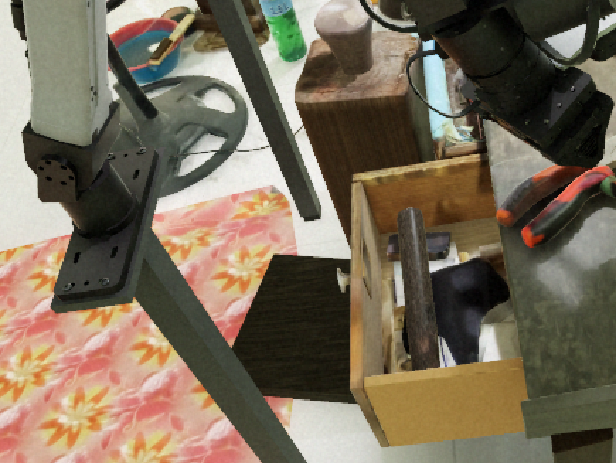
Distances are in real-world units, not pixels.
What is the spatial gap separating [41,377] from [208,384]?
28.90 inches

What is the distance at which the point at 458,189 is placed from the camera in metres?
0.828

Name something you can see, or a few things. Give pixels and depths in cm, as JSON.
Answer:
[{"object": "hammer", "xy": [426, 354], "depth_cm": 72.5}, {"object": "red handled pliers", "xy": [513, 203], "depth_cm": 69.2}]

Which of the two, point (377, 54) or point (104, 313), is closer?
point (377, 54)

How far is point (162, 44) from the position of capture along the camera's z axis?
2197mm

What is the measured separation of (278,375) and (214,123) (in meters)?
0.821

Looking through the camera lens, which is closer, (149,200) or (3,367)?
(149,200)

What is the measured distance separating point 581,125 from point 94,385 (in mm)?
1266

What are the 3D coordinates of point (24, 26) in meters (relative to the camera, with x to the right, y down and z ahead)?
(-0.223, -0.163, 0.632)

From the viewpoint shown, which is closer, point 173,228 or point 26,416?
point 26,416

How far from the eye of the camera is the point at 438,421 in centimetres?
70.0

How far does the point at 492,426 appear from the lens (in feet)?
2.317

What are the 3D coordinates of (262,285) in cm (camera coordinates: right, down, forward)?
(-9.1, 11.0, 158.8)

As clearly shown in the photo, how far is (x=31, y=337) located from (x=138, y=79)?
84.8cm

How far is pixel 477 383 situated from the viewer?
64.6 cm

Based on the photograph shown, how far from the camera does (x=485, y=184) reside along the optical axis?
0.821 meters

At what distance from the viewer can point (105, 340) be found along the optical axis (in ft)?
5.456

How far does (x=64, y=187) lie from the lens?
736 millimetres
